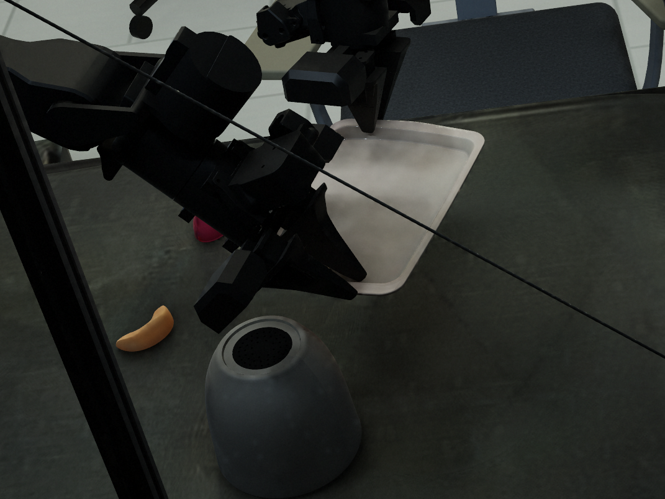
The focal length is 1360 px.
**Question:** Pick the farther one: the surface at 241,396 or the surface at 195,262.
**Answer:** surface at 195,262

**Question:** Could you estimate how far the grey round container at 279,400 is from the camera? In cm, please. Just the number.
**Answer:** 105.5

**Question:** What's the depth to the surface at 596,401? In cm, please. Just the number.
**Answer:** 112.5

